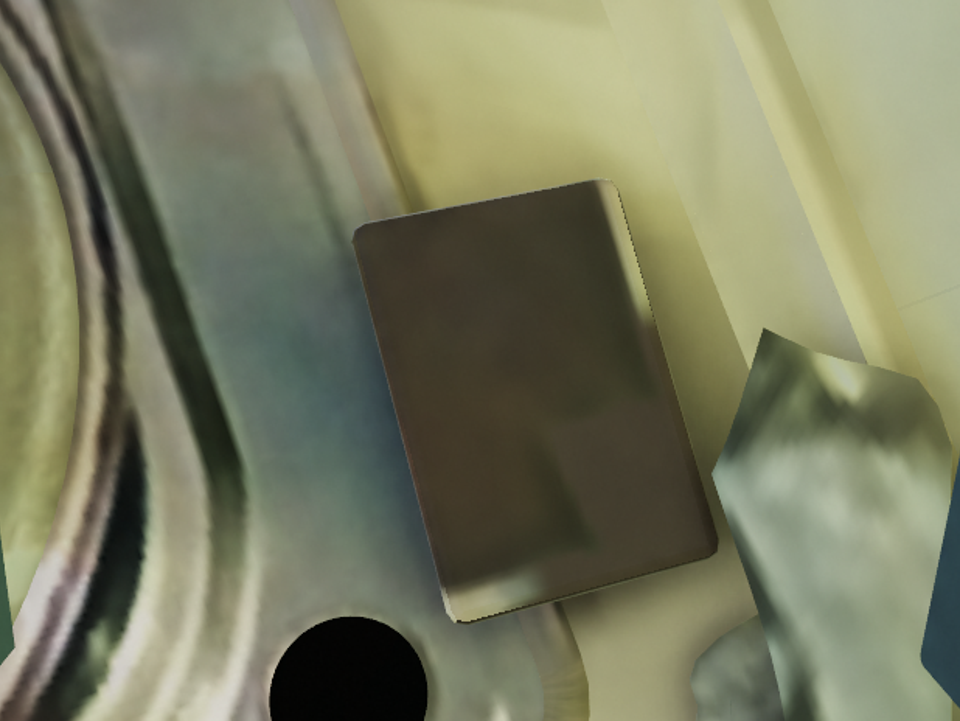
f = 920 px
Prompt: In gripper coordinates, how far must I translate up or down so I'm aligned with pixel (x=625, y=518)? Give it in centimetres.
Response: It's 5.3 centimetres down.

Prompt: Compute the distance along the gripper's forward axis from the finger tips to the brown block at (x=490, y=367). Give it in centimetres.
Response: About 13.3 centimetres.

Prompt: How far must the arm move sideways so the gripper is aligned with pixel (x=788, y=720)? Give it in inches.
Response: Something like 3.0 inches to the right.

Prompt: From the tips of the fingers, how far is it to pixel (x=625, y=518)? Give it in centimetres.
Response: 13.9 centimetres away.

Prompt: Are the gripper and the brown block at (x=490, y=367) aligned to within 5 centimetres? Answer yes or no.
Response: yes

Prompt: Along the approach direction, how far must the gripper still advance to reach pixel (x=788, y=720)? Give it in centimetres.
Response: 10.2 centimetres from the fingertips.

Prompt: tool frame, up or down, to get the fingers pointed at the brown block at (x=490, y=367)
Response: Move the gripper down.

